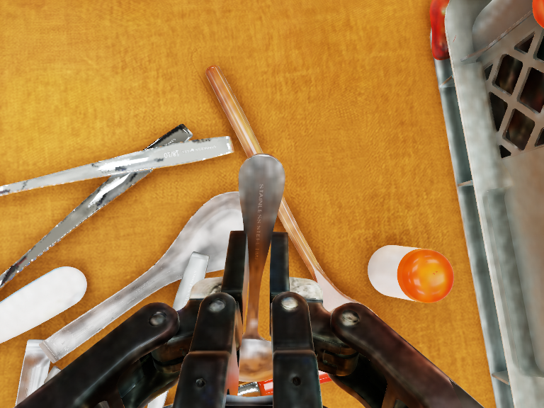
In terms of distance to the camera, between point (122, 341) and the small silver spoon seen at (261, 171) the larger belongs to the small silver spoon seen at (261, 171).
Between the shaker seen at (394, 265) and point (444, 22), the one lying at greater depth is point (444, 22).
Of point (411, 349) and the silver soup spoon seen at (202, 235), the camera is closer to point (411, 349).
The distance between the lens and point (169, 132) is 25.5 cm.
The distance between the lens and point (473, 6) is 26.4 cm.
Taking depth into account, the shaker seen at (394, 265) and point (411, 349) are 11.3 cm apart.
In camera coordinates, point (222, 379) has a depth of 9.9 cm.
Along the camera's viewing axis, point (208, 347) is 11.2 cm out.
